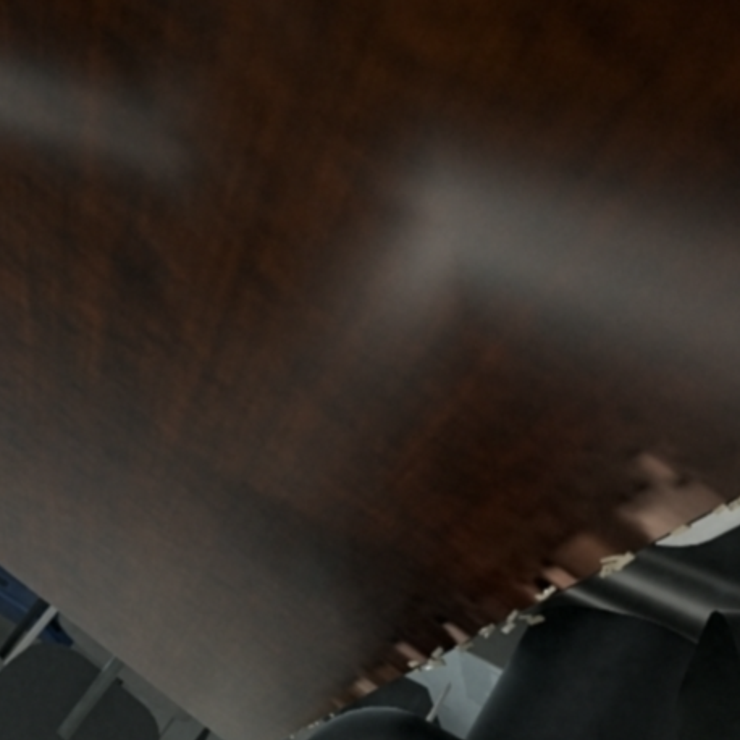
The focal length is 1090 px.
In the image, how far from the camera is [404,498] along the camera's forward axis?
10.2cm

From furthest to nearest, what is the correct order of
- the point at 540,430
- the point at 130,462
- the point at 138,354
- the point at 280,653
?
the point at 280,653, the point at 130,462, the point at 138,354, the point at 540,430

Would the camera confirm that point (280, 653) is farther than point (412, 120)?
Yes

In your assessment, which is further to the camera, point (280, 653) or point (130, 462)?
point (280, 653)

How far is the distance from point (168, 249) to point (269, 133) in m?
0.023

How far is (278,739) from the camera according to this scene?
0.211 metres

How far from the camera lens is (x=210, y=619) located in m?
0.174

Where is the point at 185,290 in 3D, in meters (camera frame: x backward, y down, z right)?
(-0.096, -0.007, -0.016)

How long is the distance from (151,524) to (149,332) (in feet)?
0.182

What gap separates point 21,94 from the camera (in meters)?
0.086

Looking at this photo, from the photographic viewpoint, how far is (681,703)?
0.416 feet

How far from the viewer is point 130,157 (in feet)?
0.277

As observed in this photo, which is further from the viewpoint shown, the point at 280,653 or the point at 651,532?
the point at 280,653

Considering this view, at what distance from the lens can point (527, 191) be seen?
0.063 meters

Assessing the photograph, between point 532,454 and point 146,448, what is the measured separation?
0.205ft

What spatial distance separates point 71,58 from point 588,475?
0.161 feet

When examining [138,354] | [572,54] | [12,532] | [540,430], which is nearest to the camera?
[572,54]

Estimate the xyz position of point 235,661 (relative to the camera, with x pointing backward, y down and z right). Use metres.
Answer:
(-0.186, 0.050, -0.023)

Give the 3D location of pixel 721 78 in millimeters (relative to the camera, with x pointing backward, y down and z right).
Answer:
(-51, -13, 16)

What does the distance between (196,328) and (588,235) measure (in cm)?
4.7

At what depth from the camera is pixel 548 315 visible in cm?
7.0

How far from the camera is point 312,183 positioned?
0.074 meters

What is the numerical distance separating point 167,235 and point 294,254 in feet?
0.048
